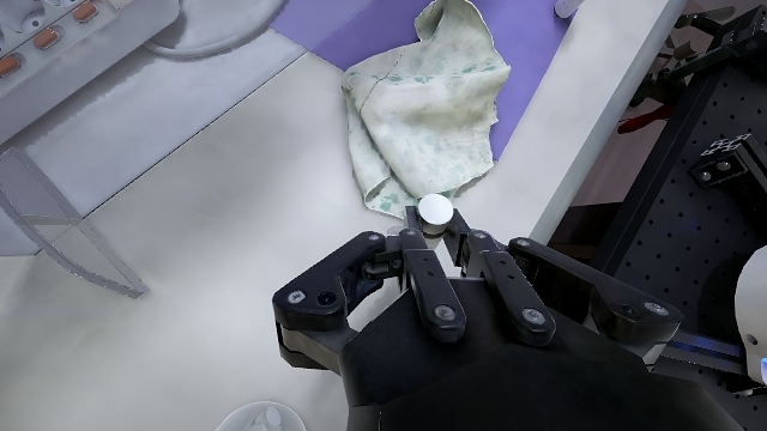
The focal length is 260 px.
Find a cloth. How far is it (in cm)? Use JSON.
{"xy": [409, 128], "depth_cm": 29.4}
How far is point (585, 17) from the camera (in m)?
0.351
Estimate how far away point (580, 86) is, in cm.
34.6
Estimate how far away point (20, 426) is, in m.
0.257
